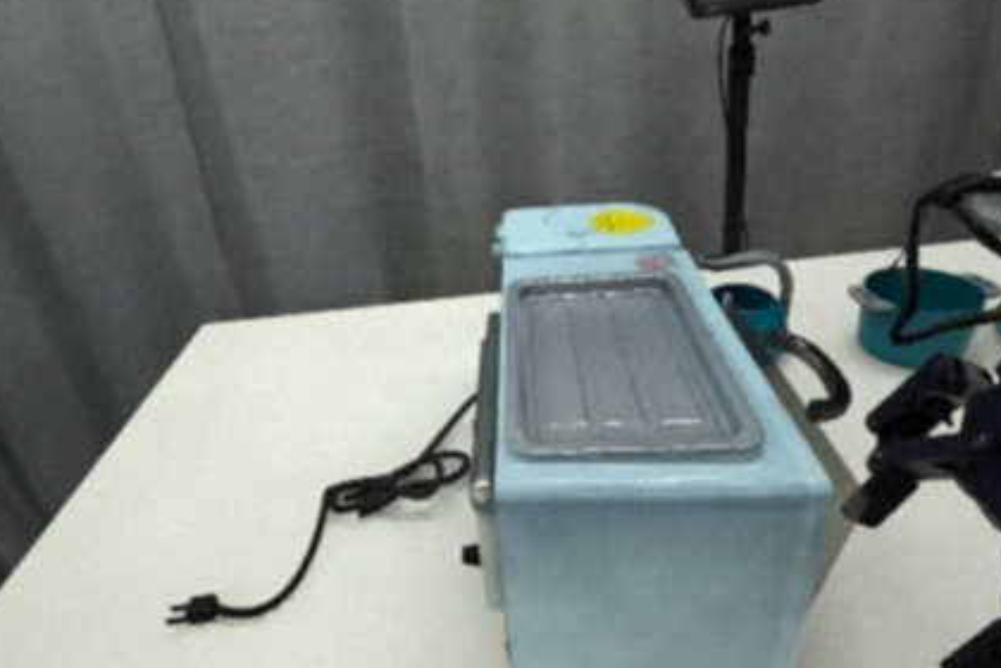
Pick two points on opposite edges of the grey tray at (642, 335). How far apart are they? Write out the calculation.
True size ≈ 14.6 cm
Edges: (505, 365), (724, 360)
Size in pixels = sqrt((724 - 505)^2 + (365 - 360)^2) = 219 px
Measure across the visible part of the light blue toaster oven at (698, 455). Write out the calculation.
True size ≈ 21.9 cm
Edges: (474, 439), (848, 467)
Size in pixels = sqrt((848 - 474)^2 + (467 - 439)^2) = 375 px
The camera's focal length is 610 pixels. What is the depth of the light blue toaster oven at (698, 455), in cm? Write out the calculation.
Distance = focal length * true size / size in pixels = 610 * 21.9 / 375 = 35.6 cm
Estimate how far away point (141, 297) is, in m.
1.261
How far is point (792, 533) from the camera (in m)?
0.332
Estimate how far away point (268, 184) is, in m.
1.152
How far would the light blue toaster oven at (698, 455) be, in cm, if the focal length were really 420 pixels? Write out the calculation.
Distance = focal length * true size / size in pixels = 420 * 21.9 / 375 = 24.5 cm
